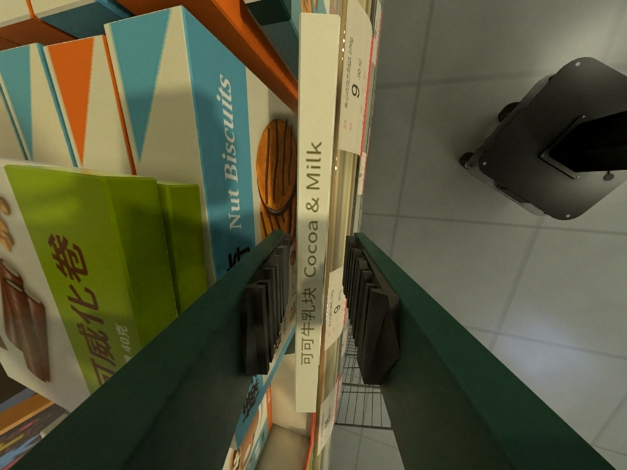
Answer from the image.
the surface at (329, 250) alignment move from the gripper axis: 1 centimeter right, 2 centimeters down
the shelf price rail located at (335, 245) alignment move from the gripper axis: 2 centimeters right, 2 centimeters down
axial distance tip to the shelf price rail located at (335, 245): 7 centimeters
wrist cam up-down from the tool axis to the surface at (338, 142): 6 centimeters up
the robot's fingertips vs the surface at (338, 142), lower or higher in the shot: lower
